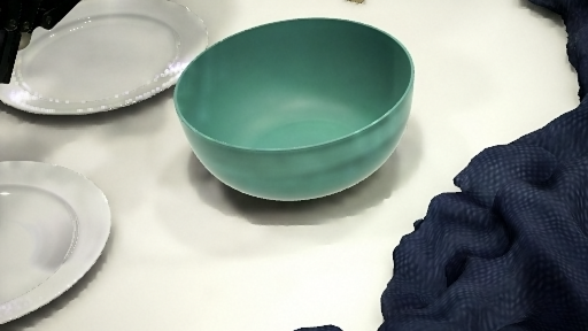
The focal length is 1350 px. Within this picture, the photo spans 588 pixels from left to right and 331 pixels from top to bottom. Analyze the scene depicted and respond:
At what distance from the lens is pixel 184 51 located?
3.650ft

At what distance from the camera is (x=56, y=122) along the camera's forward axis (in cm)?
106.1

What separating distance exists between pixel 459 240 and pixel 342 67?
22.5 cm

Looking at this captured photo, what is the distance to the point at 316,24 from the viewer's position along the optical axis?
3.309 ft

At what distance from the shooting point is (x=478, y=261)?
793 mm

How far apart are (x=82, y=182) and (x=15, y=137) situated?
0.355 feet

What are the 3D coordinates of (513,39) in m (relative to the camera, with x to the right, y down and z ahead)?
(0.177, -0.101, 1.082)

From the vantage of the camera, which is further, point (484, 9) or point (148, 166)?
point (484, 9)

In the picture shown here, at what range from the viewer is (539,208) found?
31.94 inches

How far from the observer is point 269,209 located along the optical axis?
0.94 metres

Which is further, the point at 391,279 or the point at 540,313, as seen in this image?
the point at 391,279

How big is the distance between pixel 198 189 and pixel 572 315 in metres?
0.32

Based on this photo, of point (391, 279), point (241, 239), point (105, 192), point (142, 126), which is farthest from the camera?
point (142, 126)

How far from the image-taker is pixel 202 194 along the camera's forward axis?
37.83 inches

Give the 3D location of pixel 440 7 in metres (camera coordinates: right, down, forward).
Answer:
(0.124, -0.133, 1.138)

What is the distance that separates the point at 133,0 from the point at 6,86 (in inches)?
6.08

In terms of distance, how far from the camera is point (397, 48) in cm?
96.7
